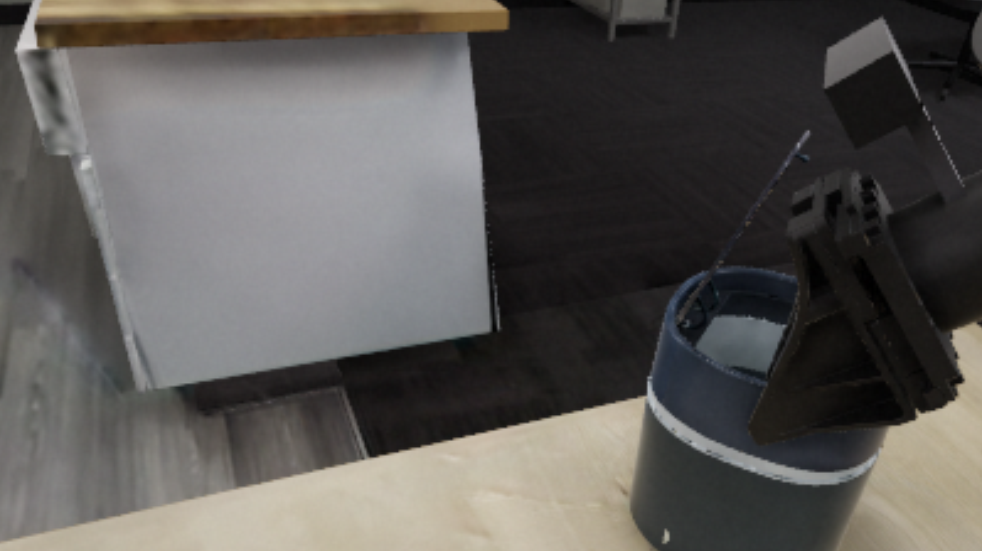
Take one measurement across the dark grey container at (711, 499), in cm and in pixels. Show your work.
Physical size: about 12.2 cm
Edges: (632, 479), (843, 533)
Size in the image = sqrt((843 - 632)^2 + (533 - 479)^2) = 218 px
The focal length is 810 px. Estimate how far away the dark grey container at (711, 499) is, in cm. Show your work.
Depth = focal length * physical size / size in the image = 810 * 12.2 / 218 = 45.3 cm
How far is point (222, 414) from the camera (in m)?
1.82
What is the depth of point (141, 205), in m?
1.58
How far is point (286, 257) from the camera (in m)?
1.73
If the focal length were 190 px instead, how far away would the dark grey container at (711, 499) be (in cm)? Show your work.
Depth = focal length * physical size / size in the image = 190 * 12.2 / 218 = 10.6 cm
